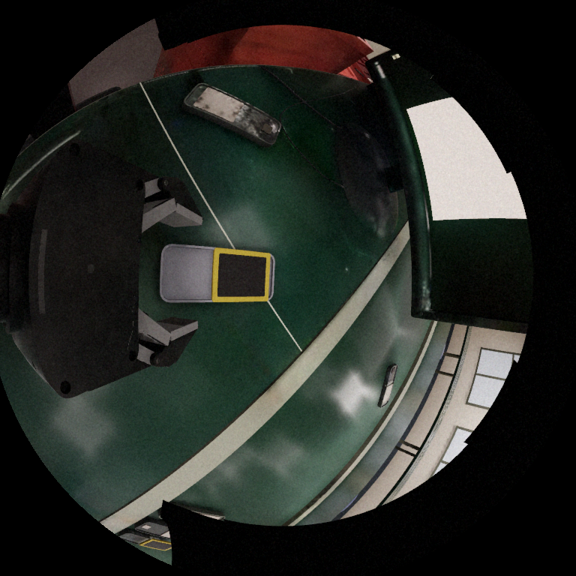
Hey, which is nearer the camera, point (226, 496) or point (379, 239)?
point (226, 496)

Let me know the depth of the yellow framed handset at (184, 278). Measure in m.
0.166

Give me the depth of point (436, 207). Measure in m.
0.232

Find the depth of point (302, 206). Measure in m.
0.250

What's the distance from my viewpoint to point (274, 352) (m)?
0.239

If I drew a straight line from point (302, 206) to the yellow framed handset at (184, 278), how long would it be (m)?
0.167

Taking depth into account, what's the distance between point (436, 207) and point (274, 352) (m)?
0.304

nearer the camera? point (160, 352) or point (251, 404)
point (160, 352)

